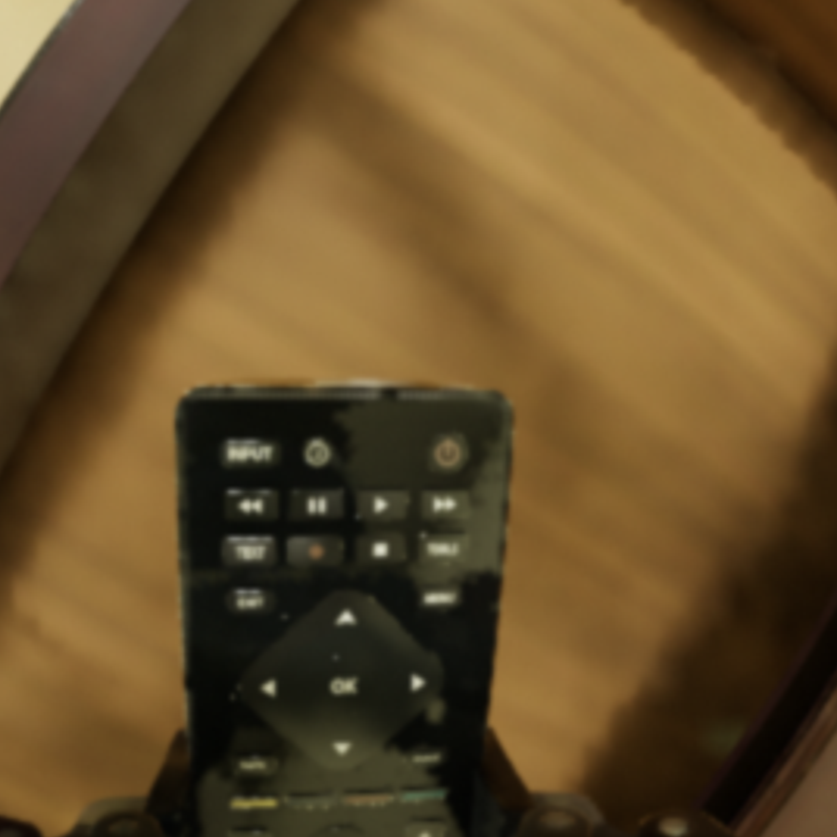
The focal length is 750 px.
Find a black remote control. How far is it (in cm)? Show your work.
Location: (313, 726)
Endpoints: (185, 671), (493, 671)
Size in pixels = 493 - 185 = 308 px
Physical size ≈ 5.4 cm
Depth = focal length × physical size / size in pixels = 750 × 5.4 / 308 = 13.1 cm
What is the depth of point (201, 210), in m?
0.224
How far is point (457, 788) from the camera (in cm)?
13.1
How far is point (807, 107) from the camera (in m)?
0.235
